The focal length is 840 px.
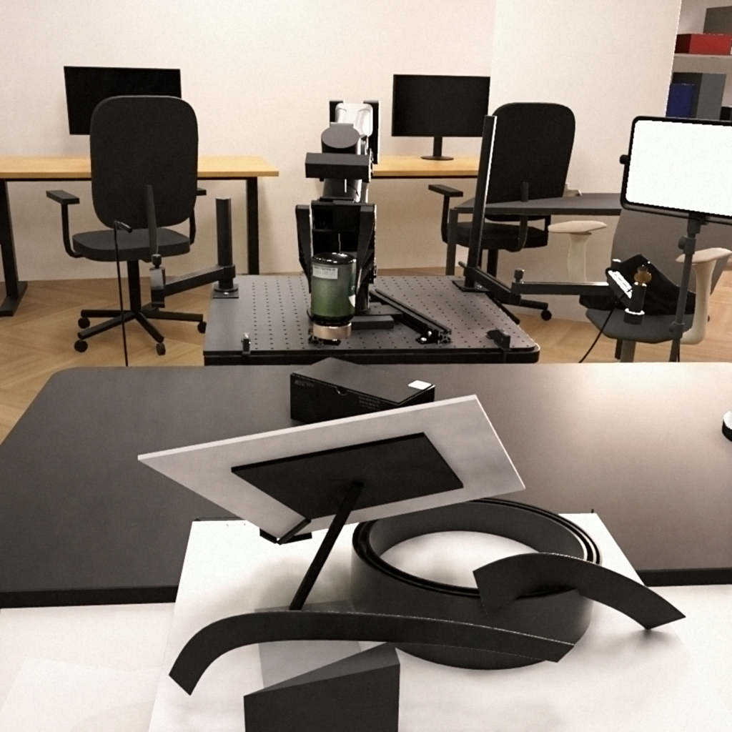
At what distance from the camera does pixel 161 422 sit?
4.231 ft

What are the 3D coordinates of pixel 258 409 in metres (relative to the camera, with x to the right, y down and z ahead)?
(-0.173, 0.070, 1.347)

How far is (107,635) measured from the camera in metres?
0.845

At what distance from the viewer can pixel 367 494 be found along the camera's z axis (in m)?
0.694

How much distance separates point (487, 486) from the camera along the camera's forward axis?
72.4cm

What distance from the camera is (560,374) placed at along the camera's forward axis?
60.41 inches

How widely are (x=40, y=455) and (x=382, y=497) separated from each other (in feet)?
2.174

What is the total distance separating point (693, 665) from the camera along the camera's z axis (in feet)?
2.170

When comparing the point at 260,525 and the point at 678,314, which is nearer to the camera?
the point at 260,525

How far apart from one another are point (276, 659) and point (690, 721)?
30.9cm

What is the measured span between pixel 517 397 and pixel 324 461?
846 millimetres

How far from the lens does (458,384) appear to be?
1.476 metres

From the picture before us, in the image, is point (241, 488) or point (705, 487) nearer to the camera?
point (241, 488)

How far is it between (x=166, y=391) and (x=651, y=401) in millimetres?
822

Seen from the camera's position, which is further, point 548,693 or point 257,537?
point 257,537

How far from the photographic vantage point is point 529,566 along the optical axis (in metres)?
0.627

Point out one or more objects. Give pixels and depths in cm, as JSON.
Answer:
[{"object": "white board", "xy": [490, 475], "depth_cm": 70.3}, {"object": "green bottle", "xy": [324, 279], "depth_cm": 116.8}]

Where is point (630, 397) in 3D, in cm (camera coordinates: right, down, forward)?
(45.5, 5.3, 143.9)
